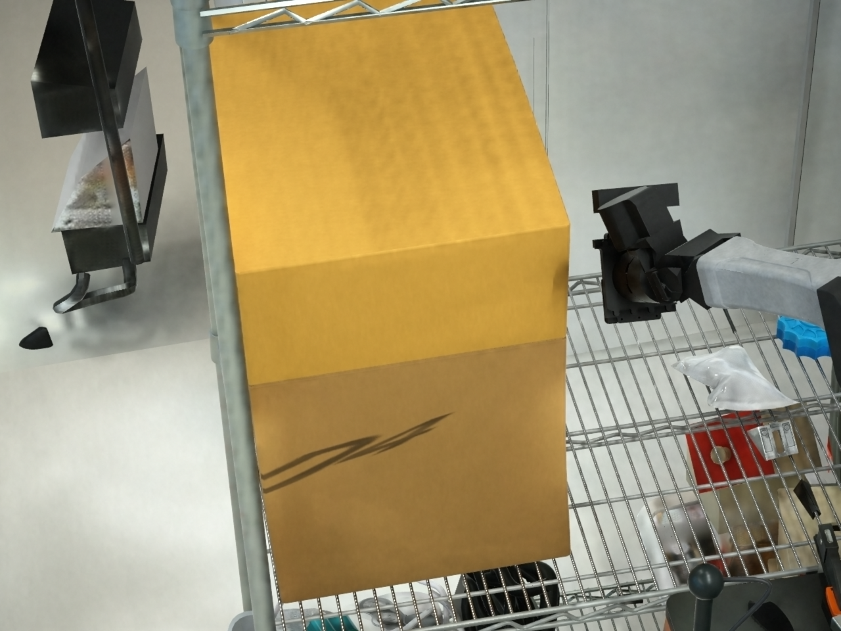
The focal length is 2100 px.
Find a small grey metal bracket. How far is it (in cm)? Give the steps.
Position in the image: (766, 436)
Opposite edges: (755, 445), (793, 435)
Size in pixels = sqrt((793 - 755)^2 + (445 - 435)^2) = 39 px
Actual size: about 4.4 cm
Distance = focal length * actual size / size in pixels = 2100 * 4.4 / 39 = 236.9 cm
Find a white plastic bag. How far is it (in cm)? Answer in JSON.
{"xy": [729, 388], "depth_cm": 242.7}
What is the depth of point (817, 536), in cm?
222.4
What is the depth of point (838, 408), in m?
2.461
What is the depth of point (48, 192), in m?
3.970
